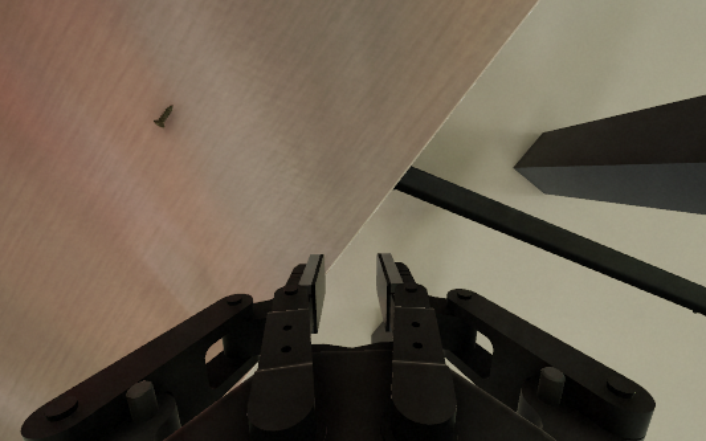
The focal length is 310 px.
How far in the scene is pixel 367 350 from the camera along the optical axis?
3.26 inches

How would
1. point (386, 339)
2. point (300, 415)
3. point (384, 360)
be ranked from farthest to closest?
point (386, 339), point (384, 360), point (300, 415)

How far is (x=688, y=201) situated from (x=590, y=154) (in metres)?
0.20

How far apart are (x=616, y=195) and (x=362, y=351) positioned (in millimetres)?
828

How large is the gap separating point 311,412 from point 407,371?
0.02 m

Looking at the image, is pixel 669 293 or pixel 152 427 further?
pixel 669 293

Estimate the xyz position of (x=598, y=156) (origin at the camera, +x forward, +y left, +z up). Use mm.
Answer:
(628, -515, 133)

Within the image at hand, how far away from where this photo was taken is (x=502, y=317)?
9.4 cm

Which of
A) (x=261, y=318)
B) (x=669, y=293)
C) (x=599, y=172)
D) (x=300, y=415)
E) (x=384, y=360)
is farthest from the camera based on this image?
(x=599, y=172)

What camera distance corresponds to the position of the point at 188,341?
3.40 inches

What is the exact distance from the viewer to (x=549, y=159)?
812 millimetres

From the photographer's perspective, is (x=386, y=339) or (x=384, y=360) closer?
(x=384, y=360)

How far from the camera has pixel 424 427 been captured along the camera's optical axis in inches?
2.00

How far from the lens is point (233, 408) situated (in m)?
0.07

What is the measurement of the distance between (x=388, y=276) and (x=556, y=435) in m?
0.07

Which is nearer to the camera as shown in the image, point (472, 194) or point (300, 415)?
point (300, 415)

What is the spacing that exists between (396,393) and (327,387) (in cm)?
2.0

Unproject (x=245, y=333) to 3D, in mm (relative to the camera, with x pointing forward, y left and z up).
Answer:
(105, 36, -38)

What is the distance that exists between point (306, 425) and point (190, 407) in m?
0.05

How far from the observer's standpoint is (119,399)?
2.71 inches

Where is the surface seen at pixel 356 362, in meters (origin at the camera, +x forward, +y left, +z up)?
(0.078, -0.001, -0.036)

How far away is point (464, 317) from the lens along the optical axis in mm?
100

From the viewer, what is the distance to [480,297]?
0.11m
